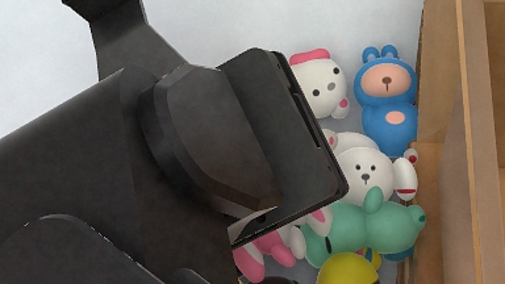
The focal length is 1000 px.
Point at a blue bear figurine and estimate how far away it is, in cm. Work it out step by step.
Position in the image: (387, 112)
Opposite edges: (361, 124), (417, 122)
Apparent span = sqrt((417 - 361)^2 + (124 - 122)^2) = 56 px
Actual span ≈ 2.8 cm
Depth = focal length * actual span / apparent span = 1000 * 2.8 / 56 = 50.0 cm
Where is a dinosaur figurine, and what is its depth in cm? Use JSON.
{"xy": [345, 233], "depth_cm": 47.5}
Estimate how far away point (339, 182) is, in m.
0.402
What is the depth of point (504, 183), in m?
0.484
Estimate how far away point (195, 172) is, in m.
0.300
